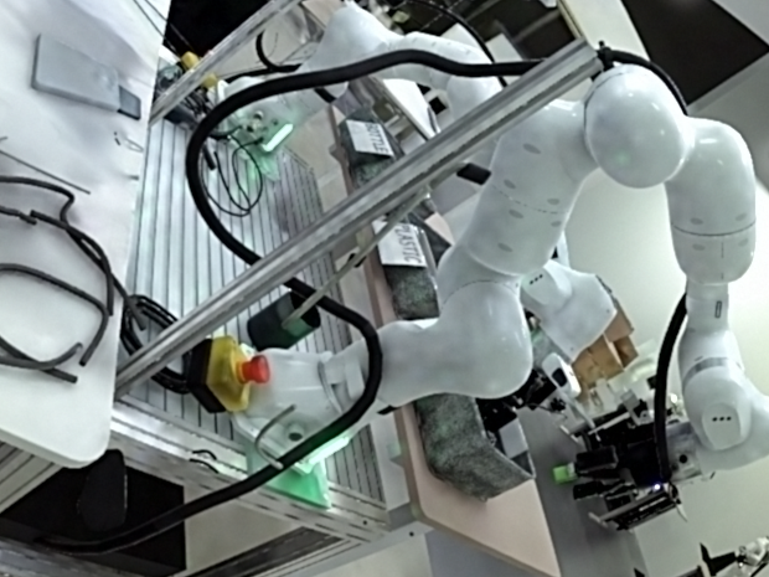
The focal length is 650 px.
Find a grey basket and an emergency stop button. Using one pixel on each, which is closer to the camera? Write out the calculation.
Grey basket: pixel (448, 457), depth ≈ 99.7 cm
Emergency stop button: pixel (221, 390), depth ≈ 82.9 cm
Depths: 82.9 < 99.7
Answer: emergency stop button
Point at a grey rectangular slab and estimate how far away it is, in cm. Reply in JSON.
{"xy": [77, 76], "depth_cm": 82.7}
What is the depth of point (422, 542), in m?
2.756
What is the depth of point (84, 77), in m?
0.841
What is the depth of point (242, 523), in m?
1.949
